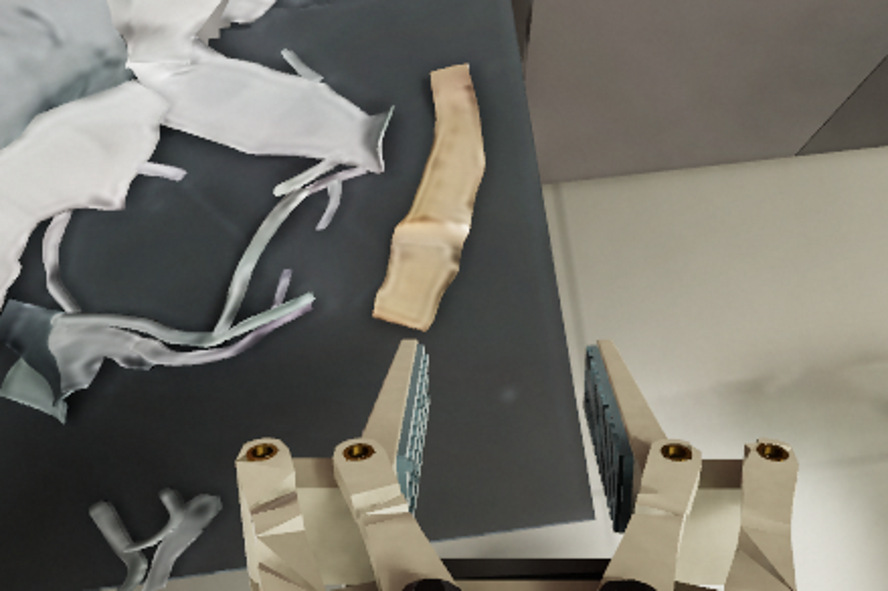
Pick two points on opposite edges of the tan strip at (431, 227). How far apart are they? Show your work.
Real size ≈ 13.1 cm
Edges: (407, 325), (469, 75)
Size in the image = √((469 - 407)² + (325 - 75)²) = 258 px
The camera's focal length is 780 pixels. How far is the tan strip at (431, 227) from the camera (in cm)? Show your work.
Depth = focal length · real size / size in the image = 780 · 13.1 / 258 = 39.6 cm
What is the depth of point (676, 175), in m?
1.227
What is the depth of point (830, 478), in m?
1.092
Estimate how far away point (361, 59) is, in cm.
42.1
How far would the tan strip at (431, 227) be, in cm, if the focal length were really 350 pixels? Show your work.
Depth = focal length · real size / size in the image = 350 · 13.1 / 258 = 17.8 cm
